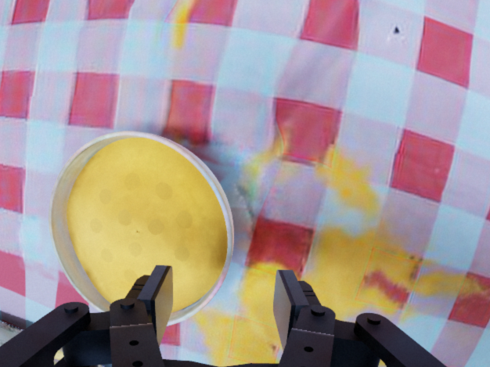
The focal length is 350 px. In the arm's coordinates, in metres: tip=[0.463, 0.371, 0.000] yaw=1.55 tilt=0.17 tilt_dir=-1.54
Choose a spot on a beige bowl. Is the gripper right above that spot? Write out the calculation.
Beige bowl: pixel (70, 267)
Where the gripper would land: (248, 235)
Error right in the image ~ -0.109 m
Error up in the image ~ -0.016 m
Image right, in the arm's axes = (cos(yaw), sin(yaw)) = (cos(1.55), sin(1.55)) = (0.021, 1.000)
Image up, in the arm's axes = (-sin(yaw), cos(yaw)) = (-1.000, 0.021)
Move = error right * image right + error up * image up = -0.109 * (0.021, 1.000) + (-0.016) * (-1.000, 0.021) = (0.014, -0.109) m
Goal = tip + move = (0.463, 0.371) + (0.014, -0.109) = (0.477, 0.262) m
Length of the move = sqrt(0.014**2 + (-0.109)**2) = 0.110 m
Lined up (within 0.02 m)? 0.110 >= 0.02, so no
